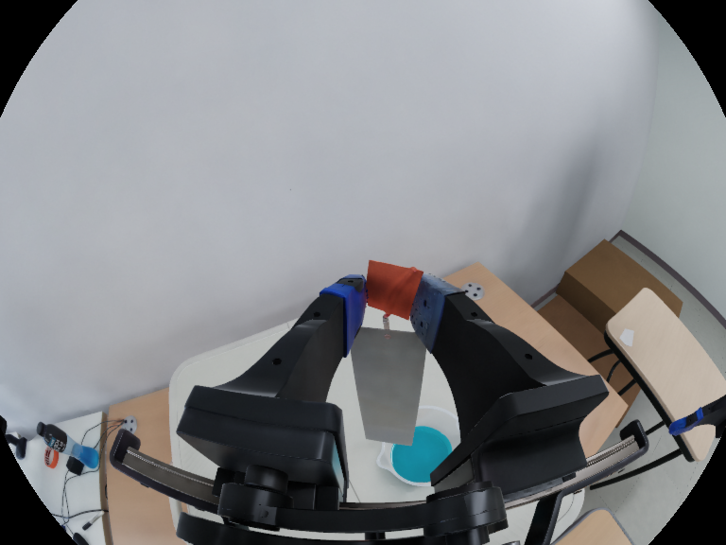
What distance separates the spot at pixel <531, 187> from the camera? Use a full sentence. The camera sees the spot at pixel <531, 187> at a depth of 0.85 metres.
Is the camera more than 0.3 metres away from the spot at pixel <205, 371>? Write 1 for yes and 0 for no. 1
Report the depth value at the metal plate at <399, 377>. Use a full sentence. The metal plate at <399, 377> sits 0.16 metres from the camera.
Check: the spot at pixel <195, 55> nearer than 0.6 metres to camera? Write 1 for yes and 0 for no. 1
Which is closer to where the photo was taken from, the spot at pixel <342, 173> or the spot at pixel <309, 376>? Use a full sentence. Between the spot at pixel <342, 173> and the spot at pixel <309, 376>, the one more in the foreground is the spot at pixel <309, 376>.
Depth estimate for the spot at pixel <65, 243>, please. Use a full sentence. The spot at pixel <65, 243> is at a depth of 0.32 metres.
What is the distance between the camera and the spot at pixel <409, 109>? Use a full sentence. The camera is separated from the spot at pixel <409, 109> by 0.51 metres.
